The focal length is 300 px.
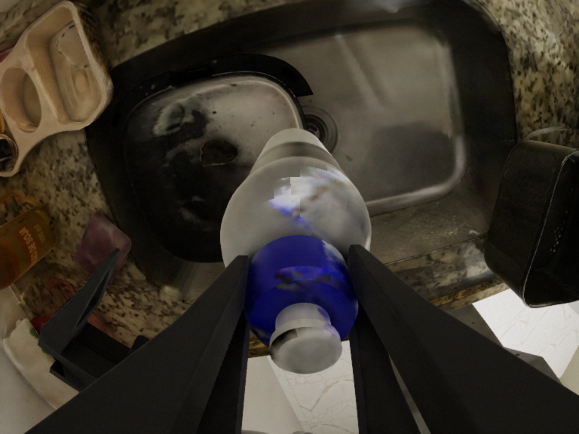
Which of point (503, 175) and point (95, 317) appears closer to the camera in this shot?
point (503, 175)

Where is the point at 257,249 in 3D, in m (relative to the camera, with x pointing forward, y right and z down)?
(0.081, -0.009, 0.009)

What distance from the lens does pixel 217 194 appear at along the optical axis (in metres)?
0.478

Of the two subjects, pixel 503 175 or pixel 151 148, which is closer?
pixel 503 175

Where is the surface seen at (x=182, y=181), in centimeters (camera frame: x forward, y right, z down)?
(46.3, -17.6, -5.9)

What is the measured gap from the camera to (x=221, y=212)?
489 mm

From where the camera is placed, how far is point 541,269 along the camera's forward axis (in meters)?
0.354

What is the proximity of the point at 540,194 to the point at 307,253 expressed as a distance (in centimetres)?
31.2

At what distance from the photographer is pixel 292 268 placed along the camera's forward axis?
0.064 meters

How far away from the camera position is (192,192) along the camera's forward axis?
1.558ft

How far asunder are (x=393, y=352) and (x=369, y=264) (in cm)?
2.3

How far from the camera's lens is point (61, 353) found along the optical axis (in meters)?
0.139

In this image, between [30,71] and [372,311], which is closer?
[372,311]

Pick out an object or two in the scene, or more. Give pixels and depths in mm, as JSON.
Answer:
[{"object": "beige sink caddy", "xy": [71, 77], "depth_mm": 259}, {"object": "dark steel wool", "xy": [208, 154], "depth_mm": 427}]

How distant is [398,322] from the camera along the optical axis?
1.72 inches

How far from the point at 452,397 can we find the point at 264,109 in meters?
0.441

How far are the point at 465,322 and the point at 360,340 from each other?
436 millimetres

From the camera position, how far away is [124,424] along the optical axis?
0.024 metres
